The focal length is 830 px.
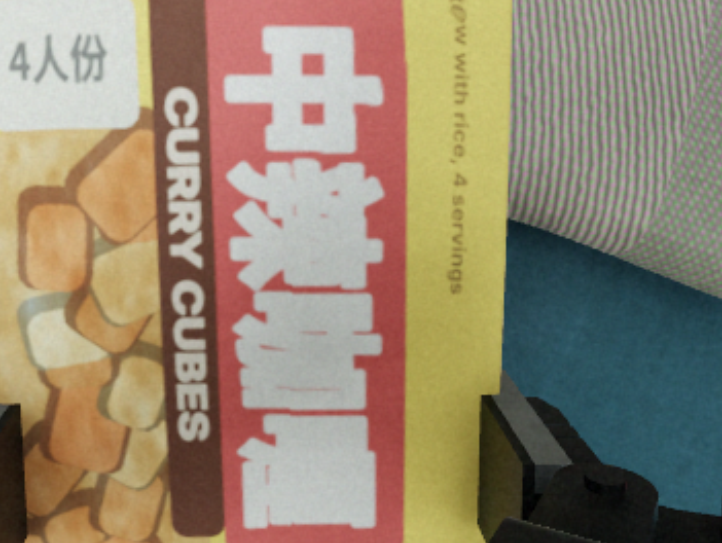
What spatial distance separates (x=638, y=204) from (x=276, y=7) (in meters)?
0.133

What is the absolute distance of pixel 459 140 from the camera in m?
0.127

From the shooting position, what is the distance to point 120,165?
12.2 centimetres

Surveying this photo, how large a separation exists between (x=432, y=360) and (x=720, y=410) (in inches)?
6.49

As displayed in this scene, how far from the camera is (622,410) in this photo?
26.2cm

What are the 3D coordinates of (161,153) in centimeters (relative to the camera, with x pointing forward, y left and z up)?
(12.2, 3.0, 1.8)

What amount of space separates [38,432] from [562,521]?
0.079m

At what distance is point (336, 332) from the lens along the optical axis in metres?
0.132

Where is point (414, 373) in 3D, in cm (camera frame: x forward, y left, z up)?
(13.5, -0.8, -1.6)

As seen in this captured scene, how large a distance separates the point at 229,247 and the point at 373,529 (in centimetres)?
5.2

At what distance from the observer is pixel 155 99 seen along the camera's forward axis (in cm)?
12.0

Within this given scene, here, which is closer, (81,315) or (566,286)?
(81,315)

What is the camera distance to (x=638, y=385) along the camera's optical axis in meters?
0.262

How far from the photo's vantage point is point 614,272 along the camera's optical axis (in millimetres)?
253

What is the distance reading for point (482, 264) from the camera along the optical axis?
132mm

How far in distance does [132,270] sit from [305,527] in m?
0.050

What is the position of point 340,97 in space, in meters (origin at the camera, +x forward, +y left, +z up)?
(0.123, 0.003, 0.026)

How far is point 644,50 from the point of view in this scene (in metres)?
0.217
